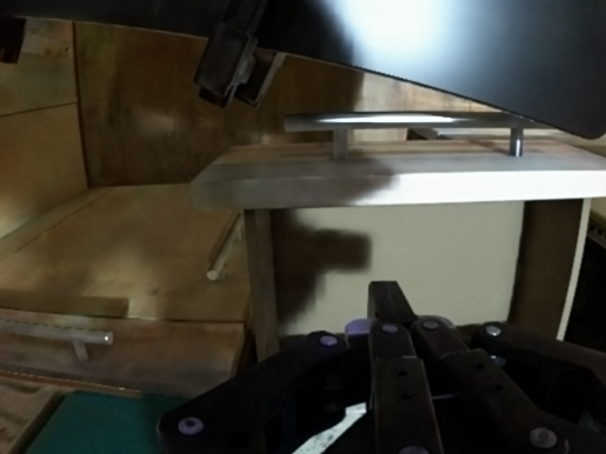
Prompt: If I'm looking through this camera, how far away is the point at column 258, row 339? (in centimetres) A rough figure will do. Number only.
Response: 30

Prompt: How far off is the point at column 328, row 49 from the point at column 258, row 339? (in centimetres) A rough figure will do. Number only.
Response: 20

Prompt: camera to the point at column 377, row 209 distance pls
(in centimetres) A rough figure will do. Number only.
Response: 35

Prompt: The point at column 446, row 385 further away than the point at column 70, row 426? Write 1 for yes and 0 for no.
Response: 0

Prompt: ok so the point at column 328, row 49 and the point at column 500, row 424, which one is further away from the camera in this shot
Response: point at column 328, row 49

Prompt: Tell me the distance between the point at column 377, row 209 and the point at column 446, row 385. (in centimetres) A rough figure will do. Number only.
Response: 26

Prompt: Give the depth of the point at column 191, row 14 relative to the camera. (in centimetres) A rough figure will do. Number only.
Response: 19

